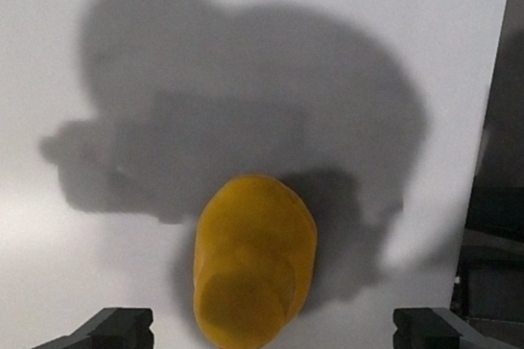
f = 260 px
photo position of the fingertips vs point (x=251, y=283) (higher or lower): lower
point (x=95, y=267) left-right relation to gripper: left
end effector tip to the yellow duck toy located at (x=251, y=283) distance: 2 centimetres
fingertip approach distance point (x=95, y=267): 8 centimetres
